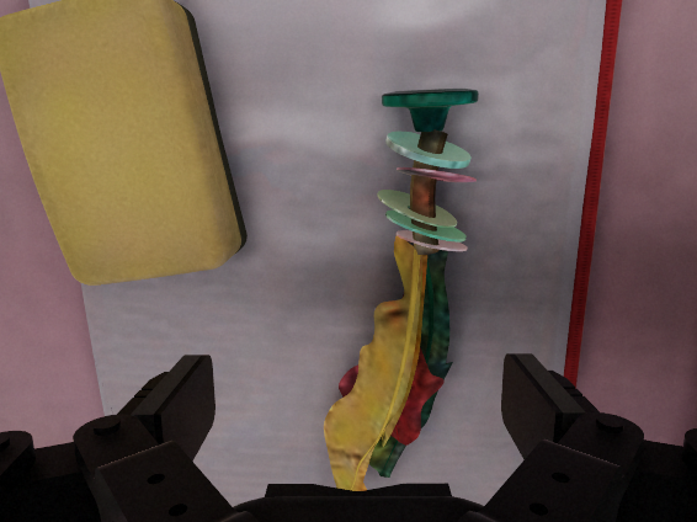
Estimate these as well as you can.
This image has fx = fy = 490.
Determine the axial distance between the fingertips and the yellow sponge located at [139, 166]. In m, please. ~0.057 m
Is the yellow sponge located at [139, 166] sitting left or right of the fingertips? Left
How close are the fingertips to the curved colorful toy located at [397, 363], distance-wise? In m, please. ~0.069 m
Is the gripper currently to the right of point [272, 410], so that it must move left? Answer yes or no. Yes
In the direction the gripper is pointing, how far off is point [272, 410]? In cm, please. ~9.8 cm
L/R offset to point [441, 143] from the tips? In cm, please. Right: 3.3 cm
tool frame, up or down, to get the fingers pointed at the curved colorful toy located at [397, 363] Down
